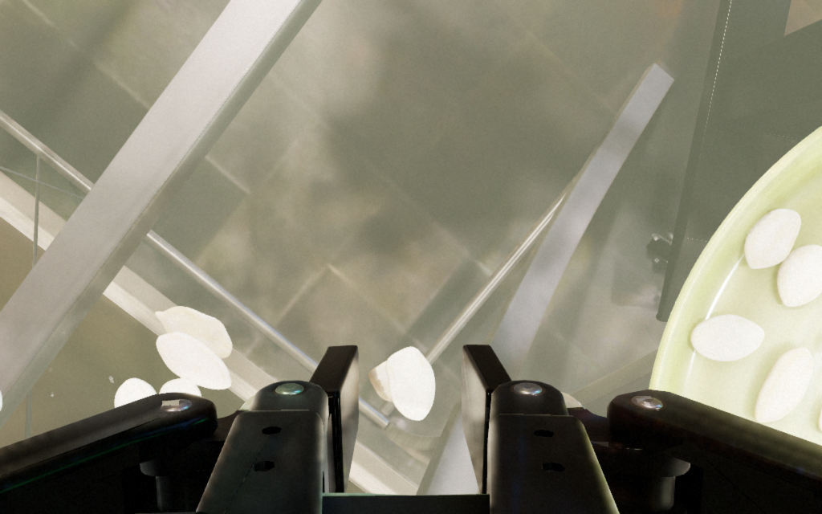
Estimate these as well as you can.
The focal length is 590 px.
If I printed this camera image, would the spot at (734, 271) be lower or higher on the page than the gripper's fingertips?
In the camera image, the spot at (734, 271) appears higher than the gripper's fingertips.
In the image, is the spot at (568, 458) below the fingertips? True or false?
True.
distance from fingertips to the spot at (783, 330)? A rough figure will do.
Close to 10 centimetres.
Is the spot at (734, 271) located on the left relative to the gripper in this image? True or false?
False.
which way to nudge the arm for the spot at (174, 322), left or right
I'm going with left.
